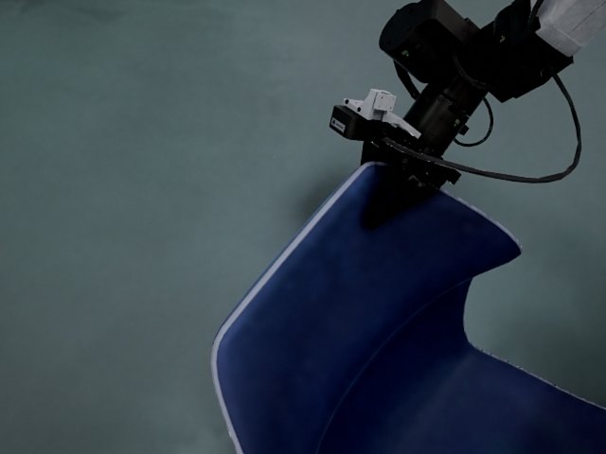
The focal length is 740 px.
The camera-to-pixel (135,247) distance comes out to 1.69 metres.
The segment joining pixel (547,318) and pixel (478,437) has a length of 0.64 metres.
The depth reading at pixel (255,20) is 2.10 metres.
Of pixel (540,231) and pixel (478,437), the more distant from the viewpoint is pixel (540,231).
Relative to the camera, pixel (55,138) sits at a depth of 1.89 metres.
